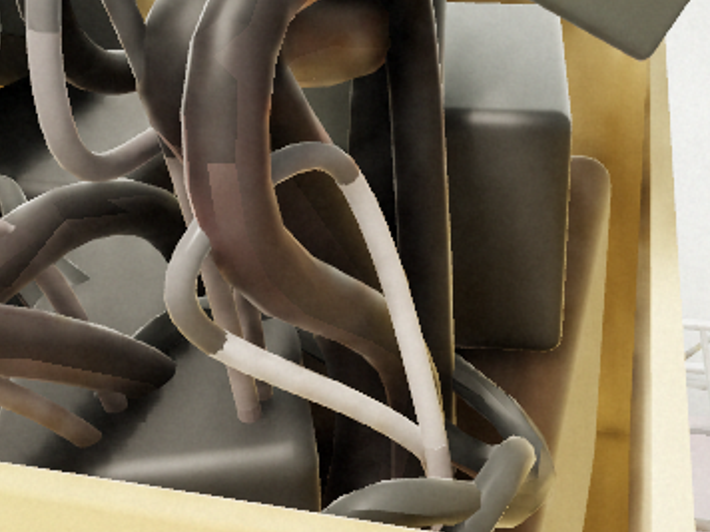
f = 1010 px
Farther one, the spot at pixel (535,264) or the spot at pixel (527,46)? The spot at pixel (527,46) is further.
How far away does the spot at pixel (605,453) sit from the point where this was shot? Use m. About 0.423 meters from the camera.
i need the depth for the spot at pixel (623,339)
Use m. 0.411 meters.
